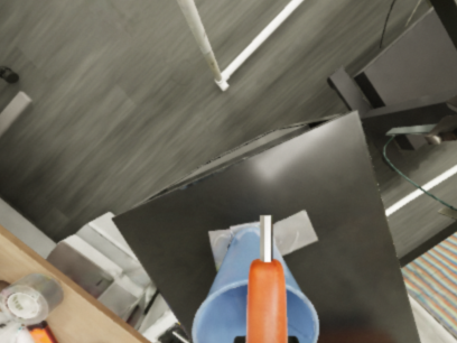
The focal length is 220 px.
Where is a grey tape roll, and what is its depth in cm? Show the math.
Location: (45, 293)
Endpoints: (19, 279), (44, 319)
Apparent span = √((44 - 19)² + (319 - 279)²) = 47 px
Real span ≈ 11.5 cm
Depth = focal length × real span / apparent span = 220 × 11.5 / 47 = 53.8 cm
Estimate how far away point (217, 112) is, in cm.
114.4
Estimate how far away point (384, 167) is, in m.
1.247
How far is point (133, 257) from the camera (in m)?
1.157
